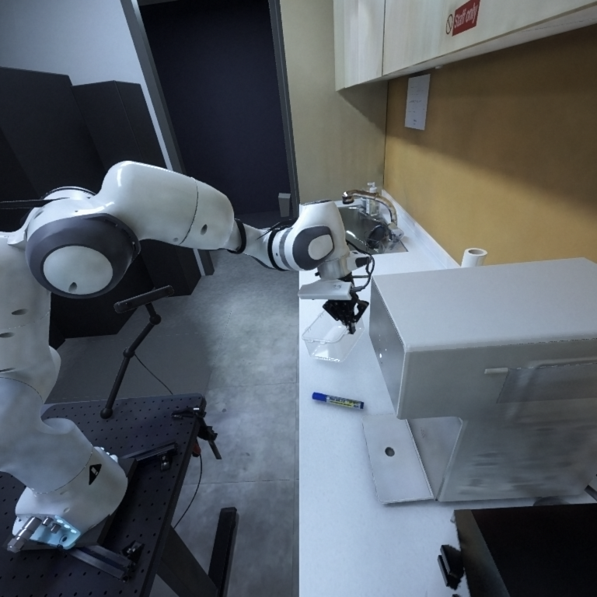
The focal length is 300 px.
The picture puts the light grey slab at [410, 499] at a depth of 53.2 centimeters.
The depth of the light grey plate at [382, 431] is 64.3 centimeters.
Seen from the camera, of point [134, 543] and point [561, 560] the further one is point [134, 543].
